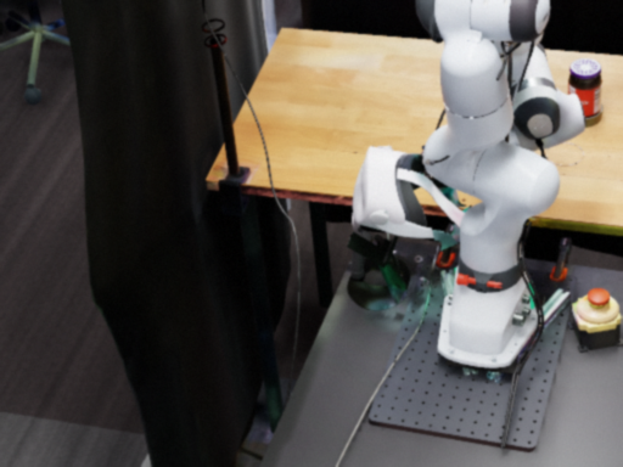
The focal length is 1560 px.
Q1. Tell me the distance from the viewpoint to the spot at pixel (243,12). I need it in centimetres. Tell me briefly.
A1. 363 centimeters.

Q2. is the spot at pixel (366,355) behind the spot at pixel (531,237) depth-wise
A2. no

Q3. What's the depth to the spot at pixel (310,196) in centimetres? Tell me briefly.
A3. Looks like 330 centimeters.

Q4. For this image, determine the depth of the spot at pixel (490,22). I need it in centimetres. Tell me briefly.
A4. Maybe 247 centimeters.

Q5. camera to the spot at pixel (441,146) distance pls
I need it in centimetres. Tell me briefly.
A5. About 269 centimeters.

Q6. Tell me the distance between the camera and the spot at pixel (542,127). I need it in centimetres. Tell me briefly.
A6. 286 centimeters, roughly.

